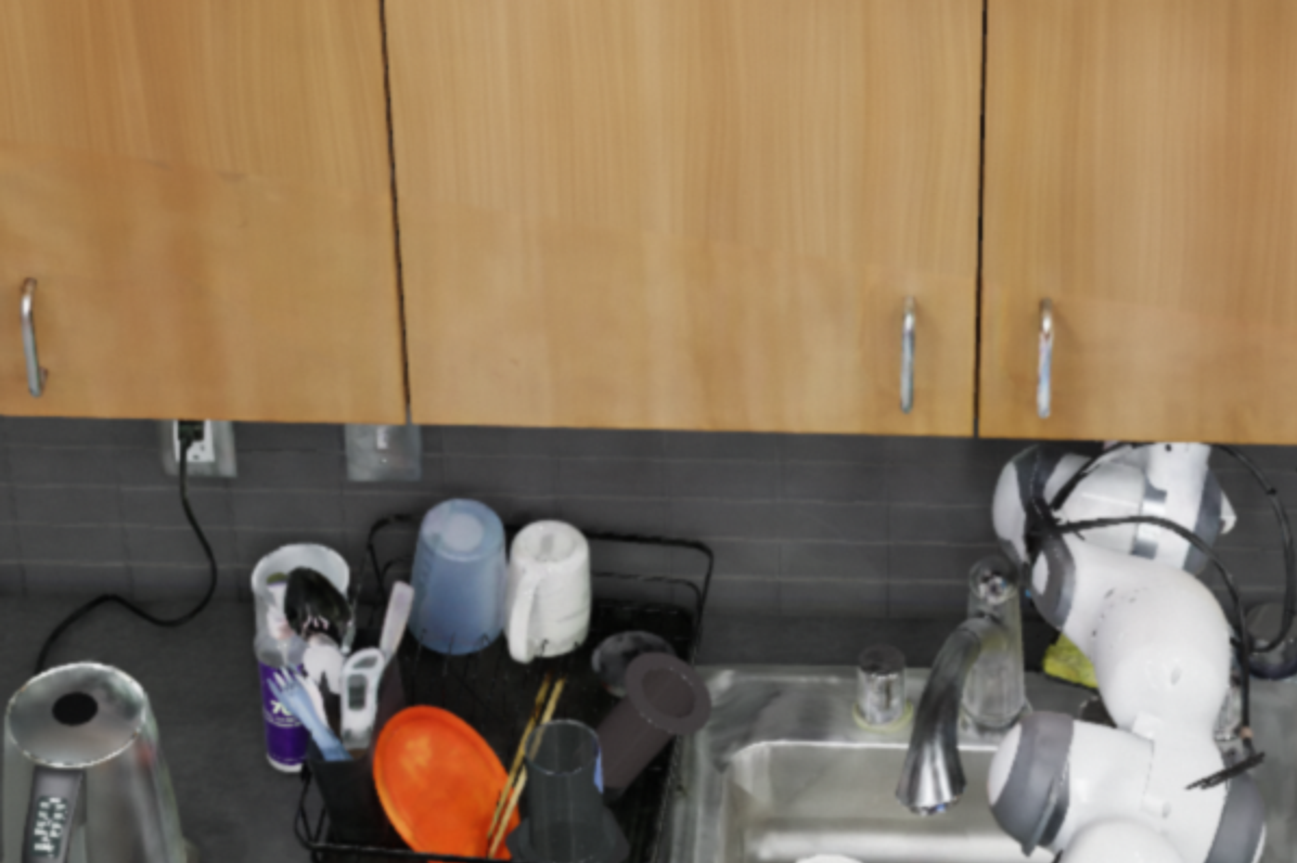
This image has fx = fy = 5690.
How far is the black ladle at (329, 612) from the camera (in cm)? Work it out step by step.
True size ≈ 6.3 cm
Edges: (284, 599), (355, 620)
Size in the image = √((355 - 284)² + (620 - 599)²) = 74 px
Depth = focal length · true size / size in the image = 5690 · 6.3 / 74 = 484.4 cm
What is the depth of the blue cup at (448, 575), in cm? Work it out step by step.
True size ≈ 8.2 cm
Edges: (412, 572), (505, 580)
Size in the image = √((505 - 412)² + (580 - 572)²) = 93 px
Depth = focal length · true size / size in the image = 5690 · 8.2 / 93 = 501.7 cm
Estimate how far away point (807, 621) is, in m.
5.115
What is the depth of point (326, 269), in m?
4.472
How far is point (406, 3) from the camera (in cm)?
429.7
